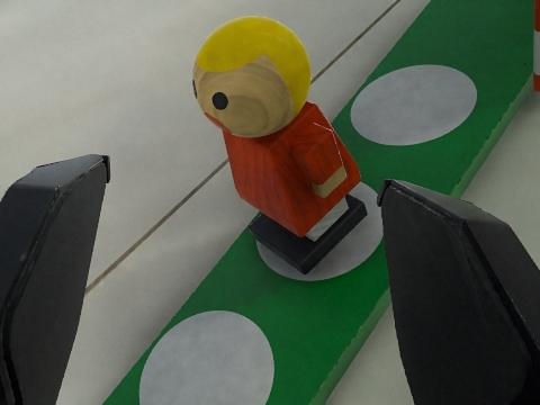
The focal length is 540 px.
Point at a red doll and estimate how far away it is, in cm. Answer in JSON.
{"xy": [286, 131], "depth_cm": 14.2}
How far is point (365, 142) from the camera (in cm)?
19.7
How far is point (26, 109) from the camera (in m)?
0.35
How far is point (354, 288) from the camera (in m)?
0.16
